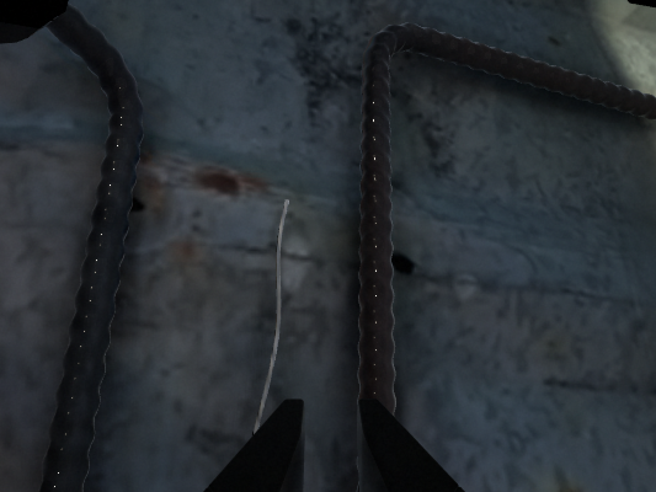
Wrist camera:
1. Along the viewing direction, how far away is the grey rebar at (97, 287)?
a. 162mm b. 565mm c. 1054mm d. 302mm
a. 162mm
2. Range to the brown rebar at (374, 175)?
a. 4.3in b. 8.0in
b. 8.0in
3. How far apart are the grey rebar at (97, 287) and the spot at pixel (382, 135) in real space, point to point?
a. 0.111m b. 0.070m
a. 0.111m
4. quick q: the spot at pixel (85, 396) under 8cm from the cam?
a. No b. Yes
a. No
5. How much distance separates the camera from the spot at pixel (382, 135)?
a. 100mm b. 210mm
b. 210mm
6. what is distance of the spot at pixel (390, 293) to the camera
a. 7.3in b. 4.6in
a. 7.3in
